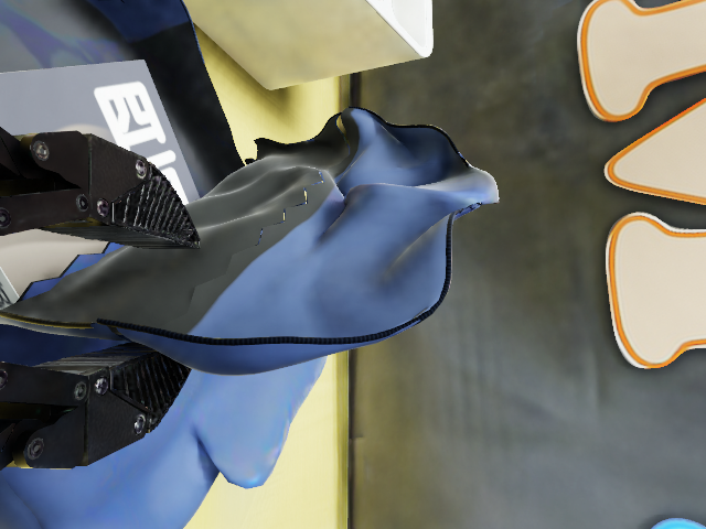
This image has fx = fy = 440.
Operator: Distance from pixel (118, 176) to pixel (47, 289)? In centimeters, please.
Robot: 12.7
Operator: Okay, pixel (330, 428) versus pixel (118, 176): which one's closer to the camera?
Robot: pixel (118, 176)
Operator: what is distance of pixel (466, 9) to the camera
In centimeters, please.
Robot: 56.2
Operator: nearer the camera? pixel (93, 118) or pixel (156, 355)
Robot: pixel (156, 355)
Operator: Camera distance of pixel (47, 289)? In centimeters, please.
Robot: 22.2
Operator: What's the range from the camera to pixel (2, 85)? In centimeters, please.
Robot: 23.2
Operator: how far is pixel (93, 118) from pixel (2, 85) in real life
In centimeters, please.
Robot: 5.0
